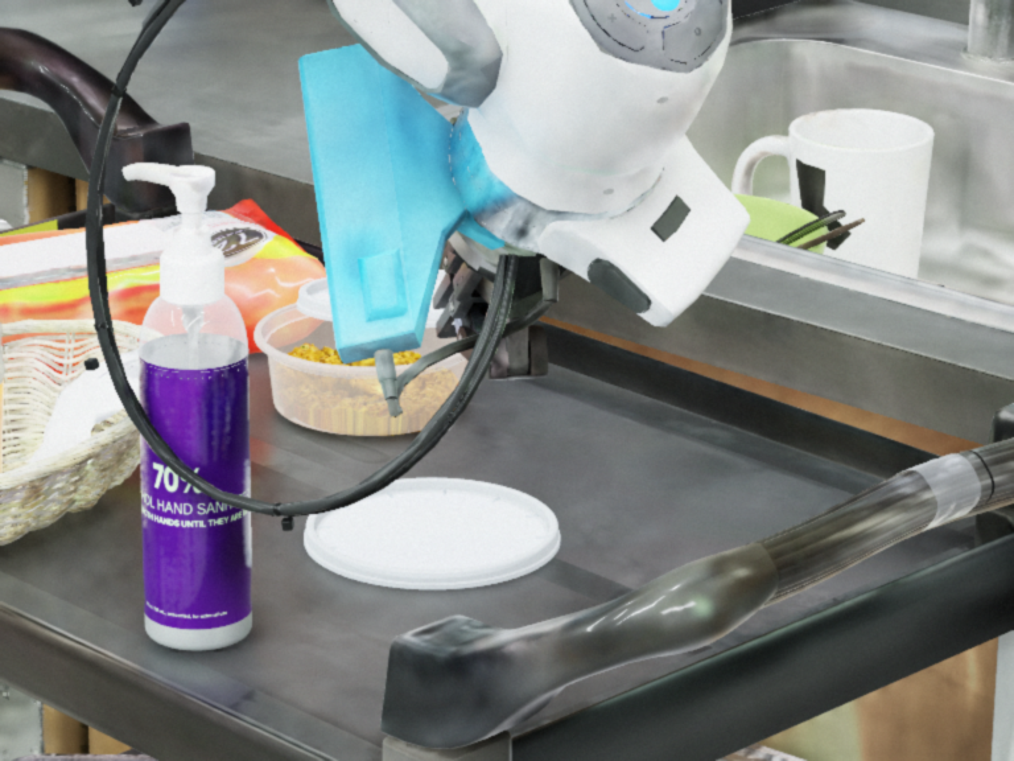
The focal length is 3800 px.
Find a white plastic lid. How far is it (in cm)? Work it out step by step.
Location: (413, 537)
Opposite edges: (303, 533), (559, 533)
Span in the image = 559 - 303 = 256 px
Actual span ≈ 11.8 cm
Distance = focal length · actual span / span in the image = 3800 · 11.8 / 256 = 175.2 cm
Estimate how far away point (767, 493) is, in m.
1.834
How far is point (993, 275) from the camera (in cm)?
241.9
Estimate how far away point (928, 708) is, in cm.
200.8
